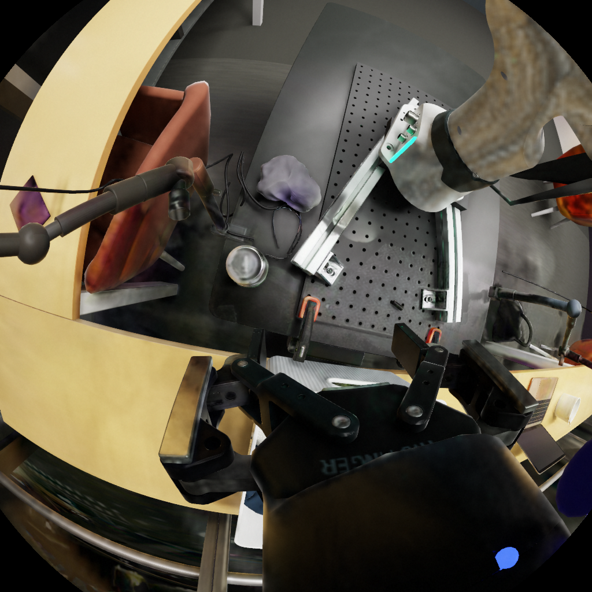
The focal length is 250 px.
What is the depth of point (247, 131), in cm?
109.6
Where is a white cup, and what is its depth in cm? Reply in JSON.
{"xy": [559, 404], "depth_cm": 61.7}
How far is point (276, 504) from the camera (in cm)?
4.5
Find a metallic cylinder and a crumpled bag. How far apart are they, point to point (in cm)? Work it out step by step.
Metallic cylinder: at (251, 260), depth ≈ 32.2 cm
Crumpled bag: at (295, 178), depth ≈ 37.2 cm
Difference across the image ≈ 15.3 cm
Depth difference = 37.2 − 32.2 = 5.0 cm
Straight-line distance = √(difference across the image² + depth difference²) = √(15.3² + 5.0²) = 16.1 cm
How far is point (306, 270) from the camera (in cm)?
38.8
